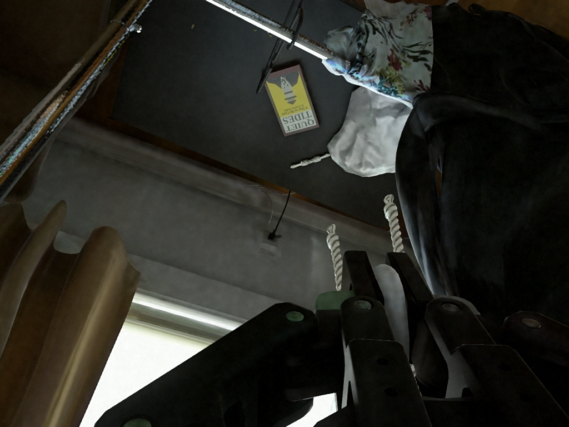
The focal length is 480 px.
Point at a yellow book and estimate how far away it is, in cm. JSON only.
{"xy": [295, 97], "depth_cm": 125.8}
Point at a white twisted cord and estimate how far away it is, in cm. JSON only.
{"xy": [390, 216], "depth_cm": 56.5}
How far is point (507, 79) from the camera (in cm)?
82.9
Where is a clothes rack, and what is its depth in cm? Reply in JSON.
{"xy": [22, 149], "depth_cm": 35.1}
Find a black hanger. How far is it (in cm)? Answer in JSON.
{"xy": [261, 84], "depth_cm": 97.3}
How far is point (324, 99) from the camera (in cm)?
128.1
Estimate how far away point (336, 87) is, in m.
1.256
